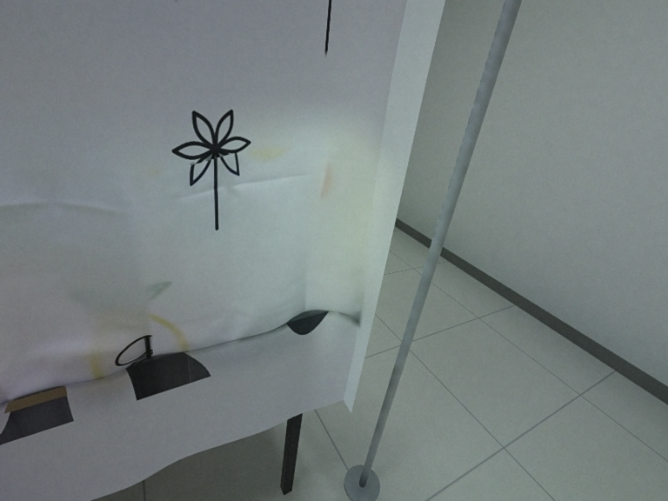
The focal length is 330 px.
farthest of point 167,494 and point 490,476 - Point 490,476.
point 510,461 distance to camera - 124.6 cm.
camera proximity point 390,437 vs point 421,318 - Point 390,437.
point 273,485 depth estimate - 106.7 cm.
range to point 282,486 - 104.4 cm.
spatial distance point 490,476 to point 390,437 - 36.5 cm.
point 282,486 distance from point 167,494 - 34.5 cm.
